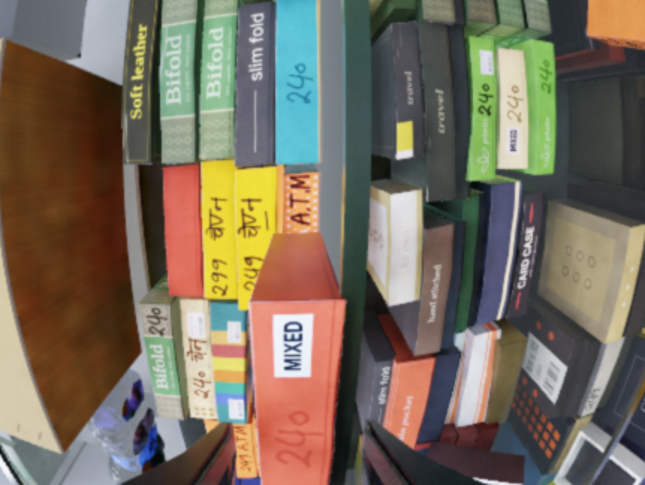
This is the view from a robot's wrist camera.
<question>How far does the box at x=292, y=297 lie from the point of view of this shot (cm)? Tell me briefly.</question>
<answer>Looks like 11.6 centimetres.</answer>
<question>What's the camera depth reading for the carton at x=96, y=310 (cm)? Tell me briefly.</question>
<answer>28.1 centimetres or so.</answer>
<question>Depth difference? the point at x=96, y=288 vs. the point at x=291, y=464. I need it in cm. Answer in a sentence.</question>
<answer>The point at x=96, y=288 is 15.7 centimetres farther back.</answer>
